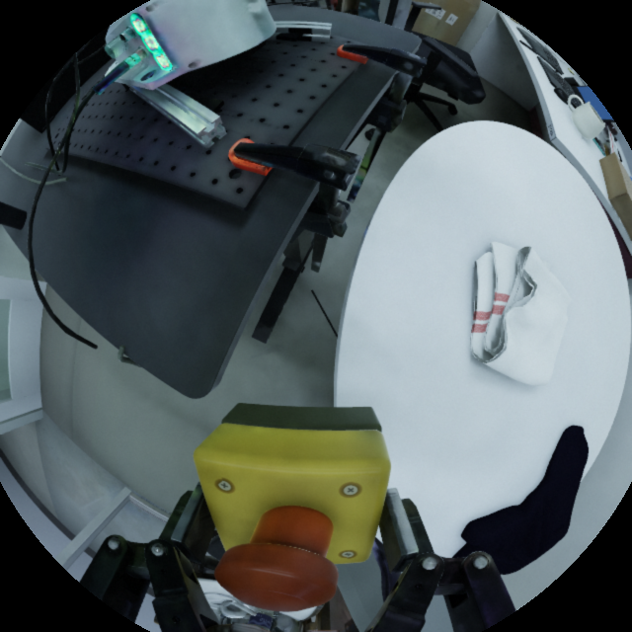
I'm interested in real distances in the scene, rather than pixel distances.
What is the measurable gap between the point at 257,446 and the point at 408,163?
0.316m

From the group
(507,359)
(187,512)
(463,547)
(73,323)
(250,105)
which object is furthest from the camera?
(73,323)

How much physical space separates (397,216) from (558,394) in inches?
15.86

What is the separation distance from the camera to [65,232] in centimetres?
17.0

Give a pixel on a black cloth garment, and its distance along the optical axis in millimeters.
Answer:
(490,525), 222 millimeters

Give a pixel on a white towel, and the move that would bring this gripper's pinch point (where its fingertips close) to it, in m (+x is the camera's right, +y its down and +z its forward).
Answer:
[522, 285], offset (0.268, -0.121, 0.130)

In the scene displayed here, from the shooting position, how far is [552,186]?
0.257 metres

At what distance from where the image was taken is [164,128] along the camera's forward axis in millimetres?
167

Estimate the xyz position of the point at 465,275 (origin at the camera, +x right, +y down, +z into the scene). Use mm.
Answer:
(174, -48, 247)

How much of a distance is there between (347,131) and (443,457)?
38.0 cm

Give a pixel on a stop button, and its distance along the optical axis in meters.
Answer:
(258, 495), 0.071 meters

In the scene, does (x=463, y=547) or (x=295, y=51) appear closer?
(x=295, y=51)

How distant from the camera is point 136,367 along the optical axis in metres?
0.950

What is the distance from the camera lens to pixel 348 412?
4.59 inches

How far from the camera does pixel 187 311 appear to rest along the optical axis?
0.177 m

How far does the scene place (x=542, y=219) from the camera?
0.835ft

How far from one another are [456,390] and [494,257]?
163 mm

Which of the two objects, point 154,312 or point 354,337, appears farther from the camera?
point 354,337

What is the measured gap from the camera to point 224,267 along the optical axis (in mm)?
178

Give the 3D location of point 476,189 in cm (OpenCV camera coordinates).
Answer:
(21.4, -17.0, 24.9)
